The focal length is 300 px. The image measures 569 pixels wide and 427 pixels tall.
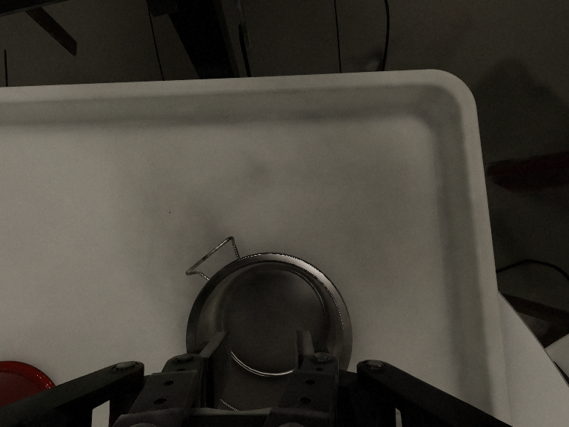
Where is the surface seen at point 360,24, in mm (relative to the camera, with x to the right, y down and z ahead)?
(267, -661, 1046)

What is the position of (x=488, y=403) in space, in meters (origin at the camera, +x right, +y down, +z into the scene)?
(0.136, 0.126, 0.197)

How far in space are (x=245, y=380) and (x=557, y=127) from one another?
1.295 metres

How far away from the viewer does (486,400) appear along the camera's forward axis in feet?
0.650

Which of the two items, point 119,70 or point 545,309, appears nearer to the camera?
point 545,309

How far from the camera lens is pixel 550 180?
97.4cm

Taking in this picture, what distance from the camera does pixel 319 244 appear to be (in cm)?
23.2

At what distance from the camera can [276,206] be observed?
0.236 m

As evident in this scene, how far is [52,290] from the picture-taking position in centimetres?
23.1

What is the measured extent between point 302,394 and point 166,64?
3.888 ft

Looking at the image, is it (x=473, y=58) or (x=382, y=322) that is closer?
(x=382, y=322)

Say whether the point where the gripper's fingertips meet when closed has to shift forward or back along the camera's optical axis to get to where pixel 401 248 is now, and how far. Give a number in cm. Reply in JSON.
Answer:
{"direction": "forward", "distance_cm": 8.1}

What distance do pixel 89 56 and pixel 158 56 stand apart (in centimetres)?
23.8

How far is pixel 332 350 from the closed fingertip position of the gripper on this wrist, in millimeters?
69

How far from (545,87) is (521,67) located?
0.108 m

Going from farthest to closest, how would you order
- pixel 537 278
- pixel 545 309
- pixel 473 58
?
1. pixel 473 58
2. pixel 537 278
3. pixel 545 309

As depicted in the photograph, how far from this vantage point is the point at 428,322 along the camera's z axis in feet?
0.735

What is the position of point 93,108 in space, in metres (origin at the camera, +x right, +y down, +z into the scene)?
(-0.144, -0.079, 0.230)

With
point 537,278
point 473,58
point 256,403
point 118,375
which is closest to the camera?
point 118,375

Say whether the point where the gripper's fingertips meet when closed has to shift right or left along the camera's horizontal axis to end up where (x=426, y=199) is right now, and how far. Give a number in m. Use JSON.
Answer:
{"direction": "right", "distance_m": 0.122}

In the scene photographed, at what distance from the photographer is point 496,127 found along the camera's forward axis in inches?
39.25

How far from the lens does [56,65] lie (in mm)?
1043

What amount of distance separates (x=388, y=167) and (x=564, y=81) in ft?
4.069

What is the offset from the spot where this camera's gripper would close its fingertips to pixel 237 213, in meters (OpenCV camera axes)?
(-0.027, -0.069, 0.086)

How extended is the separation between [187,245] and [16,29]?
53.46 inches

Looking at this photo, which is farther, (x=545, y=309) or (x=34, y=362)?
(x=545, y=309)

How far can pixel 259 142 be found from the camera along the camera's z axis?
0.793ft
